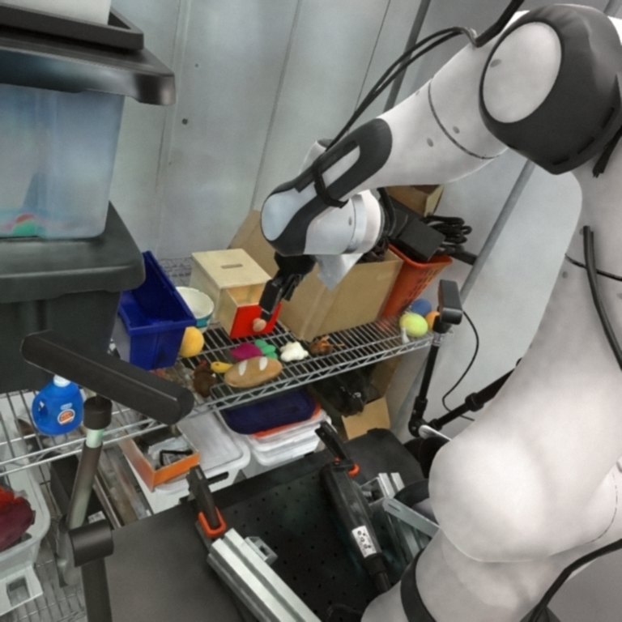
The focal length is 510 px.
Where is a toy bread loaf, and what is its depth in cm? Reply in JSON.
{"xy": [247, 374], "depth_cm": 104.7}
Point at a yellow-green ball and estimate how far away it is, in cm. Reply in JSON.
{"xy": [415, 326], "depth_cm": 139.6}
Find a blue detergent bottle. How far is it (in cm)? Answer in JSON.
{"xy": [56, 419], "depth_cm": 83.0}
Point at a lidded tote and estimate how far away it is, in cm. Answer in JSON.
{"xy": [70, 74], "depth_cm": 61.1}
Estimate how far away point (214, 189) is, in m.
2.083
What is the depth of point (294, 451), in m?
1.521
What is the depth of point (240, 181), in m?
2.146
